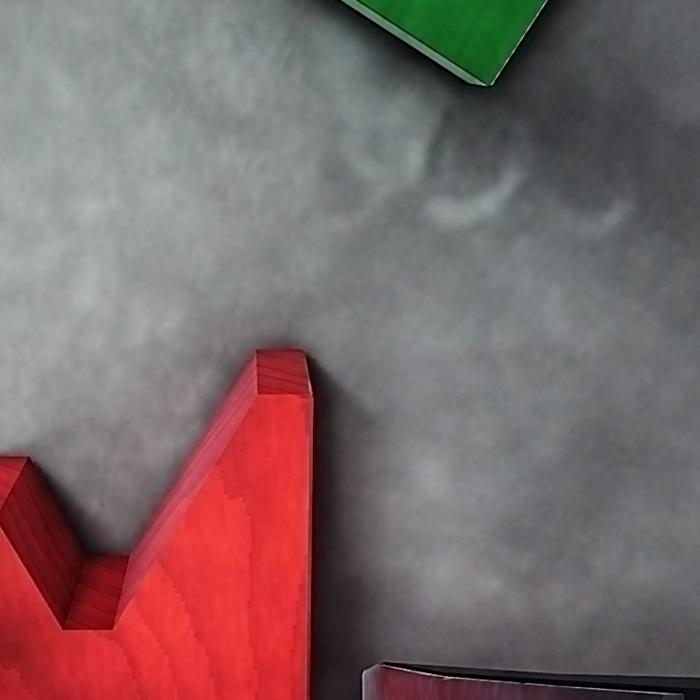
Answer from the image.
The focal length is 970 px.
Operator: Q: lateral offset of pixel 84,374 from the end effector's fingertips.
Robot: 0.2 in left, roughly.
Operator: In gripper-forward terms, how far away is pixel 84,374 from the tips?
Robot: Estimated 0.5 in.
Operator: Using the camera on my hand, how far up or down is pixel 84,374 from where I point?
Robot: Moving 1.5 in up aligns it.
